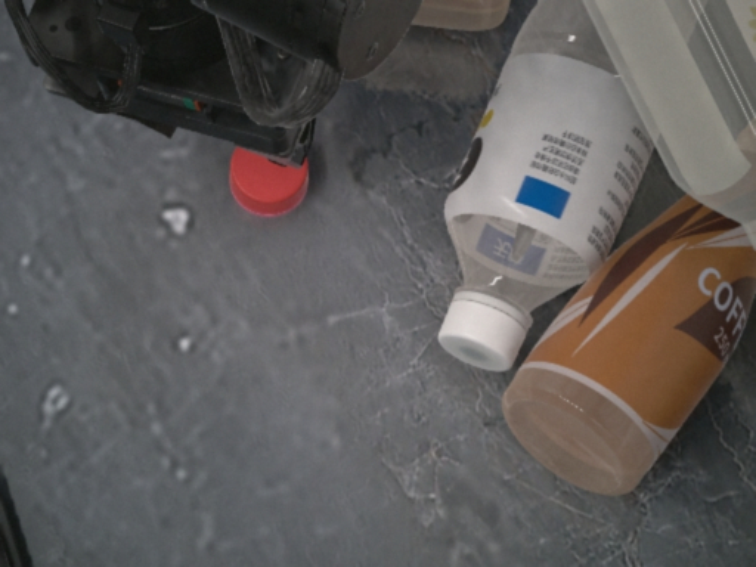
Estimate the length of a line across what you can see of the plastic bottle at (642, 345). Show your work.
Real size ≈ 5.9 cm
Endpoints: (574, 295), (705, 391)
Size in pixels = √((705 - 574)² + (391 - 295)²) = 162 px
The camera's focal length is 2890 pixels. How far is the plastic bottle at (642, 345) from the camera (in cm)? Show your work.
Distance = focal length × real size / size in pixels = 2890 × 5.9 / 162 = 105.3 cm
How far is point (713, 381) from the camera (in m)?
1.092
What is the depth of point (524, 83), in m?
1.066
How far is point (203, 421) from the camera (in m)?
1.079
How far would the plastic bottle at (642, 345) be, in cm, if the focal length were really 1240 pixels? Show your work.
Distance = focal length × real size / size in pixels = 1240 × 5.9 / 162 = 45.2 cm
